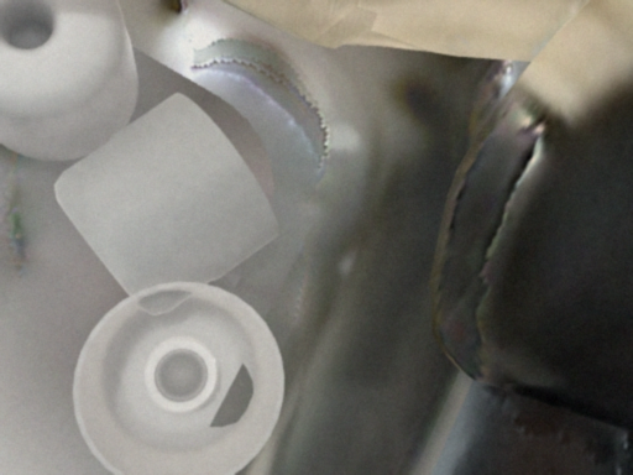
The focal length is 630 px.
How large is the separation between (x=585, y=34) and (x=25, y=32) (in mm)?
170

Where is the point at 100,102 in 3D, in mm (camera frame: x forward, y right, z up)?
(204, -70, 44)

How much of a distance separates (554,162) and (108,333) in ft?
0.504

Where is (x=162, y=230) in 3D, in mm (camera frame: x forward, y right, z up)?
(190, -46, 2)

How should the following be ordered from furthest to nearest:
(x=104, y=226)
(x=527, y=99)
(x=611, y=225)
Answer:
(x=104, y=226)
(x=527, y=99)
(x=611, y=225)

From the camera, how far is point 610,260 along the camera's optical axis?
0.308 ft

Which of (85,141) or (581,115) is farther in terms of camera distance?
(85,141)

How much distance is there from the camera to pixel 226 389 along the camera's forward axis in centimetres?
23.6

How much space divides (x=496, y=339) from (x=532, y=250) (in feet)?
0.057

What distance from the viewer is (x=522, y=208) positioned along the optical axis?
0.115 meters

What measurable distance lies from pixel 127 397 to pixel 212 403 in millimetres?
30

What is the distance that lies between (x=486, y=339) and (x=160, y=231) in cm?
10.9

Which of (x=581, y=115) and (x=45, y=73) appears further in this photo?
(x=45, y=73)

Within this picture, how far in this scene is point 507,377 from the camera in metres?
0.114

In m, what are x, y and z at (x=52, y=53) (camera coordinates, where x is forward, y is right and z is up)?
(0.190, -0.079, 0.055)

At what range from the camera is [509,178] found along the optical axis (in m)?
0.119

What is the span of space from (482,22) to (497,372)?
7.2 centimetres

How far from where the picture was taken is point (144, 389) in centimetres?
23.0

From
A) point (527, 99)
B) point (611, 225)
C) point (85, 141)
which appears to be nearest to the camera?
point (611, 225)

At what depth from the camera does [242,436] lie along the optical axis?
0.210 metres

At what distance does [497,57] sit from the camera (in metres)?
0.131

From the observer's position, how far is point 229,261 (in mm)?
209

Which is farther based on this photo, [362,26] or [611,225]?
[362,26]
